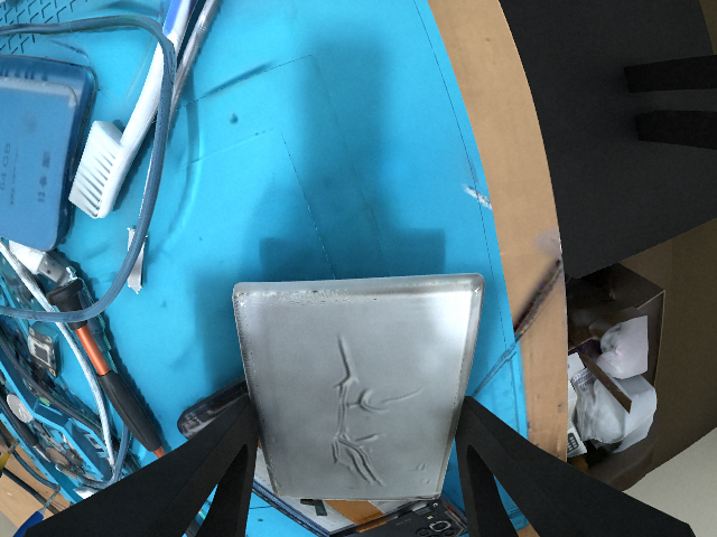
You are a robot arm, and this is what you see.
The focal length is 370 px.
The extra depth of the white cable located at column 39, row 262 over the silver phone battery located at column 403, row 376 is 21 millimeters.
Looking through the camera, the surface at column 24, row 427 is about 149 millimeters away.
When the grey cable located at column 82, row 24 and the small electronic component located at column 44, row 342 are compared by distance to the camera, the closer is the grey cable.
The blue back cover located at column 25, row 67 is at a depth of 86 millimeters.
